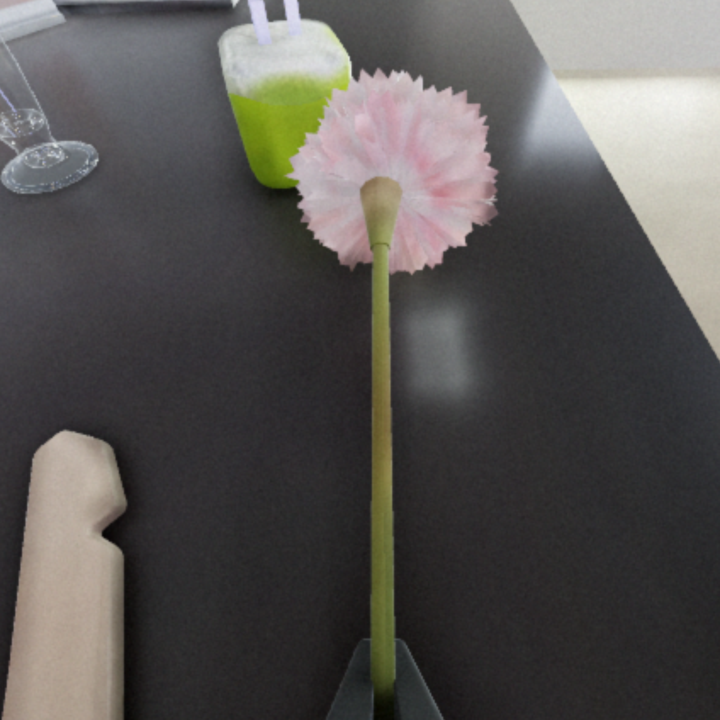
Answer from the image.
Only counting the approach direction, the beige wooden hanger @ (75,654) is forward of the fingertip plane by 13 mm.
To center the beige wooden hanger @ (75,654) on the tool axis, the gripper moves 81 mm to the left and 11 mm down.
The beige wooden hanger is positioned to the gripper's left.
